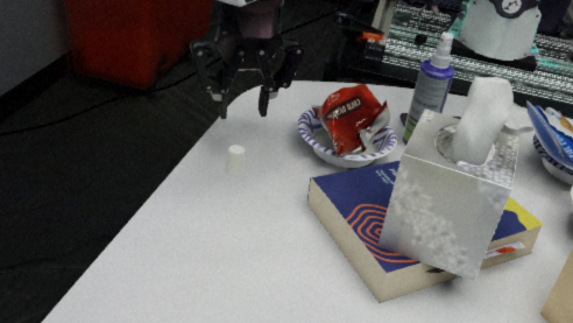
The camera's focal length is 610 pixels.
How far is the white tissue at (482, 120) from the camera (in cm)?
61.7
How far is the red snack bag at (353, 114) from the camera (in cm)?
87.4
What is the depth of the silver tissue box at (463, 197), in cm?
61.5
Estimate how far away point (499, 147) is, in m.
0.660
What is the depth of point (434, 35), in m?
1.267
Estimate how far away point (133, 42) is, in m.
2.200
